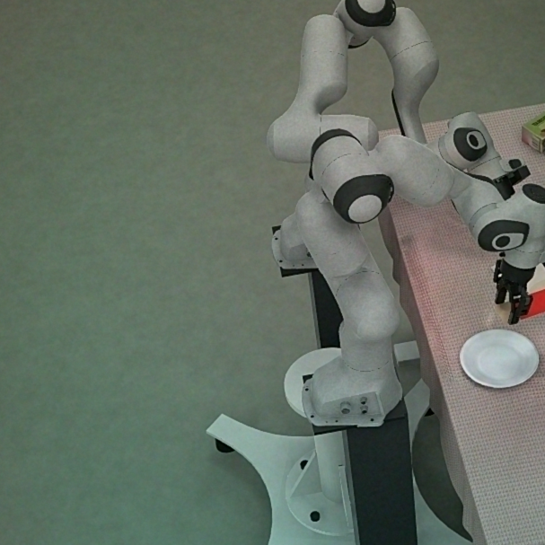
<question>how wide would u say the white plate is
Roughly is fine.</question>
<answer>roughly 0.2 meters</answer>
<question>Quick one: depth of the white plate? Roughly is fine.</question>
<answer>roughly 3.7 meters</answer>
